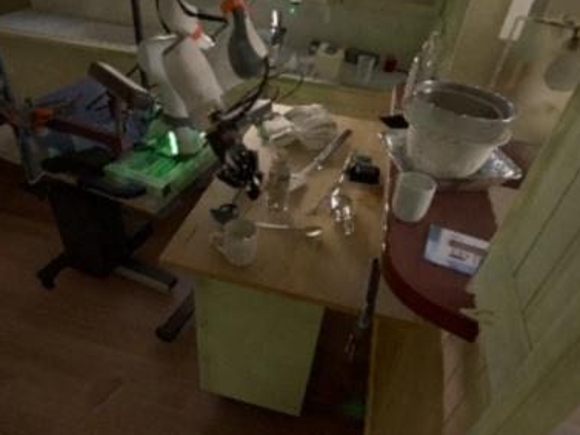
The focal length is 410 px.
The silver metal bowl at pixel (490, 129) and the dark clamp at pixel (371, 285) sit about 458 mm from each other.
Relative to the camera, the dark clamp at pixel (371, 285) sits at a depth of 917 mm.
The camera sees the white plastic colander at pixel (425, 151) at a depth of 1045 mm.
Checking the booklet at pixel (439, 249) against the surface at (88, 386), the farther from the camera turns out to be the surface at (88, 386).
